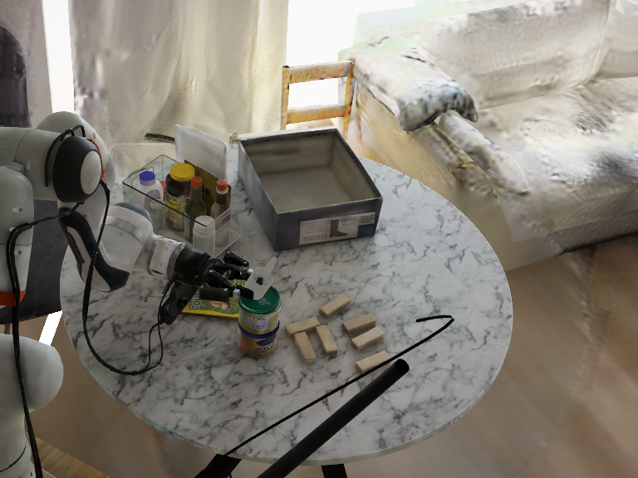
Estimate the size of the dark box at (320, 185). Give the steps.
True size: about 30.8 cm
Endpoints: (248, 197), (370, 177)
Size in the image = sqrt((370 - 248)^2 + (197 - 177)^2) = 124 px
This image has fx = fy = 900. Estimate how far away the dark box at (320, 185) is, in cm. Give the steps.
Depth = focal length * true size / size in the image = 900 * 30.8 / 124 = 223.5 cm
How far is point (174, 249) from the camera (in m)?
1.83
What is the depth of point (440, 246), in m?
2.24
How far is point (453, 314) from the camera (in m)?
2.06
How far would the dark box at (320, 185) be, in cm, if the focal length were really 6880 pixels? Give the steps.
Depth = focal length * true size / size in the image = 6880 * 30.8 / 124 = 1708.9 cm
